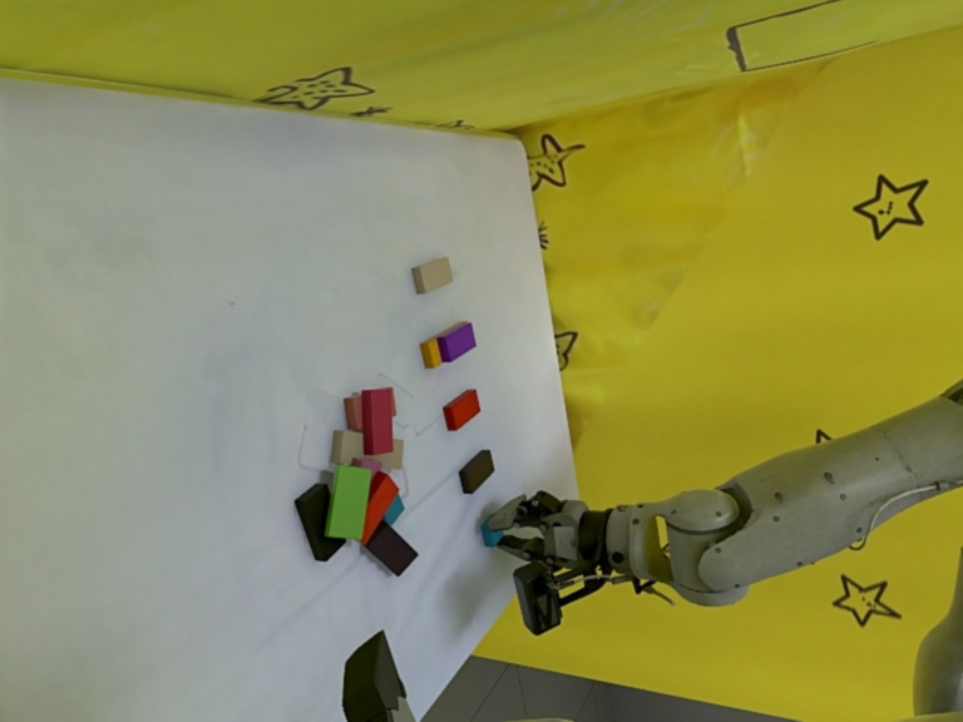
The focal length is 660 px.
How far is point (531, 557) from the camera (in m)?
0.773
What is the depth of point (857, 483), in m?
0.608
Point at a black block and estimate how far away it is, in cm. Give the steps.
Position in the image: (307, 504)
Edge pixels: (309, 489), (332, 556)
Size in pixels = √((332 − 309)² + (556 − 489)²) = 71 px
Physical size ≈ 6.2 cm
Depth = focal length × physical size / size in pixels = 660 × 6.2 / 71 = 57.6 cm
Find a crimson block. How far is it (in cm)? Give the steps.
Position in the image: (378, 429)
Edge pixels: (376, 389), (378, 454)
Size in pixels = √((378 − 376)² + (454 − 389)²) = 65 px
Physical size ≈ 5.9 cm
Depth = focal length × physical size / size in pixels = 660 × 5.9 / 65 = 59.9 cm
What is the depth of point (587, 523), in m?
0.728
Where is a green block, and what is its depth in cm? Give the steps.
Position in the image: (352, 505)
Edge pixels: (343, 537), (353, 466)
Size in pixels = √((353 − 343)² + (537 − 466)²) = 72 px
Physical size ≈ 5.9 cm
Depth = focal length × physical size / size in pixels = 660 × 5.9 / 72 = 54.1 cm
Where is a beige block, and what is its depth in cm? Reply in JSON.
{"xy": [434, 273], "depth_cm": 71.9}
